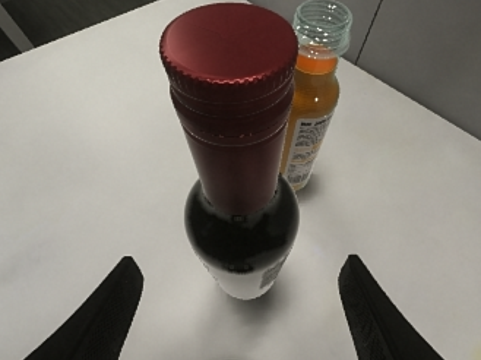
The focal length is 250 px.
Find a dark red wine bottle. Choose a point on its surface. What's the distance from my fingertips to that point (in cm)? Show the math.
Where the fingertips would meet: at (240, 268), depth ≈ 12.4 cm
Dark red wine bottle: at (237, 237), depth ≈ 10.5 cm
Ahead = object depth − fingertip depth = 10.5 − 12.4 = -1.9 cm
Right of the fingertips ≈ 0.0 cm
Down from the fingertips ≈ -1.9 cm
Straight-line distance = √(ahead² + right² + down²) = √((-1.9)² + 0.0² + (-1.9)²) = 2.7 cm
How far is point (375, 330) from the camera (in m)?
0.092
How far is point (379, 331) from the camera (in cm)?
8.8
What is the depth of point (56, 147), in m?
0.332
